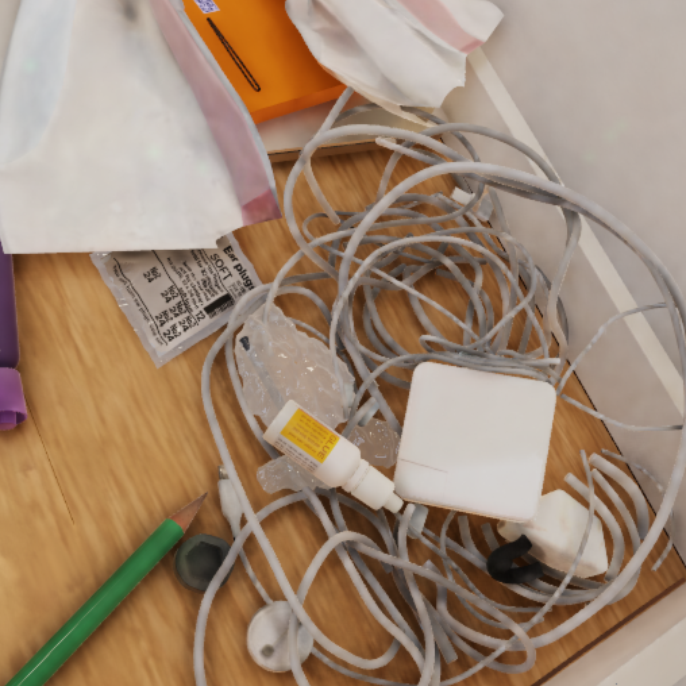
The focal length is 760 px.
Q1. Kindly provide the distance between the white power adapter at pixel column 449, row 420 and the small glue bottle at pixel column 332, row 461.
A: 3.1 centimeters
B: 6.6 centimeters
A1. B

Q2. camera to the small glue bottle at pixel column 332, row 461 distance pls
A: 16.2 centimeters
B: 35.3 centimeters
A2. B

Q3. For this image, determine the depth of the white power adapter at pixel column 449, row 420.
A: 17.5 centimeters
B: 37.9 centimeters
C: 3.7 centimeters
D: 8.1 centimeters
A3. B

Q4. Depth estimate for the point at column 62, row 123, please.
A: 62.3 centimeters
B: 39.5 centimeters
A4. B

Q5. the depth at the green pencil at pixel column 139, row 567?
A: 51.3 centimeters
B: 20.1 centimeters
C: 32.1 centimeters
D: 12.6 centimeters
A5. C

Q6. Do you think the point at column 216, row 192 or the point at column 497, row 153 is closer to the camera?
A: the point at column 497, row 153
B: the point at column 216, row 192
A6. B

Q7. Taking depth into account, what's the distance between the green pencil at pixel column 139, row 567 and the point at column 426, row 291?
A: 38.3 centimeters
B: 10.5 centimeters
C: 24.9 centimeters
D: 16.2 centimeters
A7. C

Q8. Taking depth into account, what's the distance between the point at column 419, row 64 and the point at column 607, row 22?
A: 7.1 centimeters
B: 10.9 centimeters
A8. B

